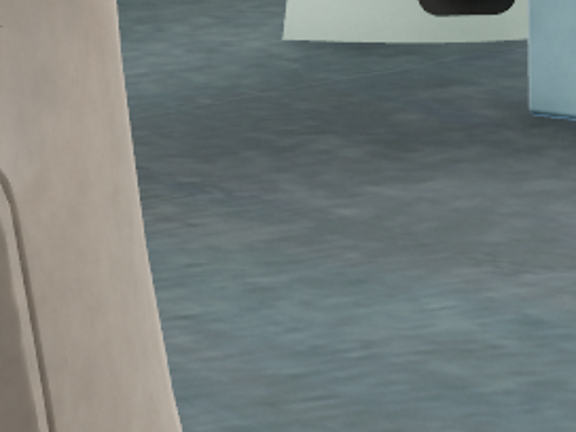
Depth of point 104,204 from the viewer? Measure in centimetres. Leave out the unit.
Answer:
51.2
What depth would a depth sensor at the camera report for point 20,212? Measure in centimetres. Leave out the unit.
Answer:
48.0
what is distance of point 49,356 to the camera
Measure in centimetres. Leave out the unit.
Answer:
48.6
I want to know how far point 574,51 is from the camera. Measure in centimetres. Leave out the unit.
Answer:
90.0
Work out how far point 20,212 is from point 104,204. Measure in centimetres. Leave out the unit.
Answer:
3.3
